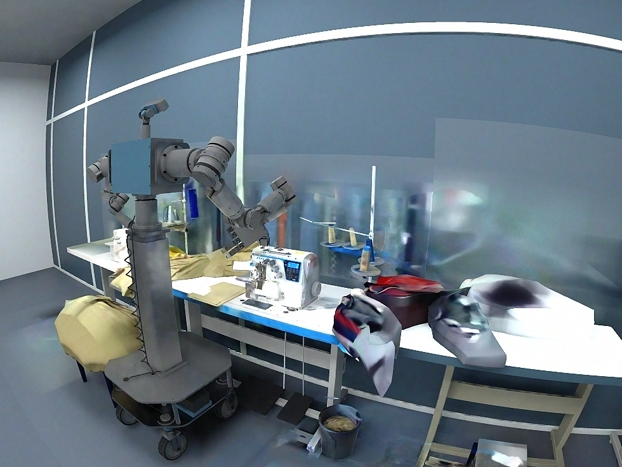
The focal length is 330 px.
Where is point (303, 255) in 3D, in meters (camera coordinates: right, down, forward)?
(-0.032, 0.095, 1.464)

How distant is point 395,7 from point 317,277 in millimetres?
1446

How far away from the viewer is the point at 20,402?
4.326ft

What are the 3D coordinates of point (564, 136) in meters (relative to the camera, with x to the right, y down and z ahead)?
(1.171, -0.447, 1.180)

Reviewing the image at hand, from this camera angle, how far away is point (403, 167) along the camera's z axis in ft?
5.153

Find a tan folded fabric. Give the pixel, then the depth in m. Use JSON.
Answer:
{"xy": [212, 293], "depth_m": 1.577}

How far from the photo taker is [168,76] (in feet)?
7.203

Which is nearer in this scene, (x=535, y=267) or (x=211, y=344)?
(x=535, y=267)

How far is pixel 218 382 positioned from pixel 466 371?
1322 millimetres

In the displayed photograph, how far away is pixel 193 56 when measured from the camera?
205.4 centimetres

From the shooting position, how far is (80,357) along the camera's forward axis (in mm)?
1349

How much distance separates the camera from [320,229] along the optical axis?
1831mm

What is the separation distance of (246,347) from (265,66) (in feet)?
6.147

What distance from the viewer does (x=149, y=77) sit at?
2.291m

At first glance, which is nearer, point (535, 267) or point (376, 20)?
point (535, 267)

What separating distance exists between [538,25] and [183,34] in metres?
2.326

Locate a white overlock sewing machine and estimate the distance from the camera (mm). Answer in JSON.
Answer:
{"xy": [300, 263], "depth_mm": 1438}

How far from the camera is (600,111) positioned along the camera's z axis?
1064mm

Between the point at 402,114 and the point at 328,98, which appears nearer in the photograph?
the point at 402,114

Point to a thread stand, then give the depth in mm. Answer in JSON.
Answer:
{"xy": [325, 243], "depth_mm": 1736}
